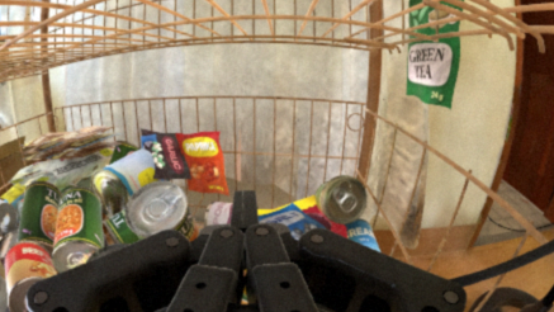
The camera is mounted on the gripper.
(1) Describe the move, relative to the hand, that would put the fingertips at the green packets at pixel 434,70.
Solution: Right by 15.4cm, then up by 8.9cm, then forward by 4.8cm.
(2) So is the point at 439,53 left of the fingers, or right of them?
Solution: Right.
(3) Please report the left/right offset of the brown drink packet at pixel 84,143 from the gripper.
Solution: Left by 23.7cm.
(4) Which of the copper-brown wire rack at pixel 373,103 and the tuna can at pixel 70,223 has the smaller distance to the fingertips?
Solution: The tuna can.
(5) For a straight-on approach to the point at 367,122, what lateral and vertical repositioning does the gripper need first?
Solution: Right by 17.6cm, then up by 2.1cm.
(6) how far is the brown drink packet at pixel 84,143 in front of gripper along the direction its pointing
Solution: About 17.6cm.
